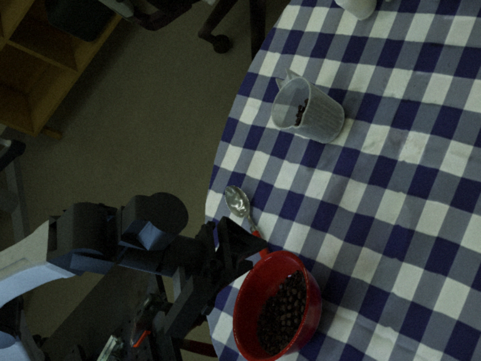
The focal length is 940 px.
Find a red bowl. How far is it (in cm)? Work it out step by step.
Pixel: (245, 318)
Endpoints: (277, 250), (277, 359)
Apparent size = 359 - 250 = 109 px
Real size ≈ 16.0 cm
Depth = focal length · real size / apparent size = 940 · 16.0 / 109 = 138.0 cm
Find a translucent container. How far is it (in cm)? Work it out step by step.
Pixel: (320, 125)
Endpoints: (276, 94), (339, 130)
Apparent size = √((339 - 276)² + (130 - 94)²) = 73 px
Real size ≈ 11.1 cm
Depth = focal length · real size / apparent size = 940 · 11.1 / 73 = 142.9 cm
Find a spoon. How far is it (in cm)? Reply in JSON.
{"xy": [237, 207], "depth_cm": 155.2}
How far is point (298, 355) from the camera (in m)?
1.335
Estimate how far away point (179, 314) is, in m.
1.158
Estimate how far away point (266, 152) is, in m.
1.552
